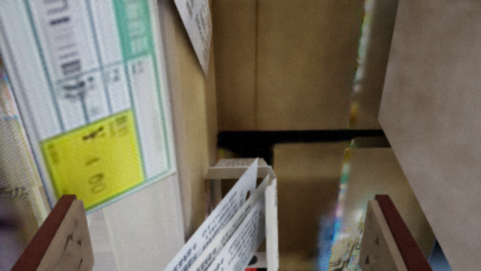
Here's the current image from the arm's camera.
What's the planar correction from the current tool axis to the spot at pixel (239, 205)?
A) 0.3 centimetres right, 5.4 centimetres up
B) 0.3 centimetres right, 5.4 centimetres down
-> B) 0.3 centimetres right, 5.4 centimetres down
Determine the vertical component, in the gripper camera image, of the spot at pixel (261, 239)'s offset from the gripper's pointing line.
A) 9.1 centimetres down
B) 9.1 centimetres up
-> A) 9.1 centimetres down
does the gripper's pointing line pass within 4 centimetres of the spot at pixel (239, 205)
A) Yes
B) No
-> B) No
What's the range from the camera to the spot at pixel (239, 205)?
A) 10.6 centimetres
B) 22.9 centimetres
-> B) 22.9 centimetres
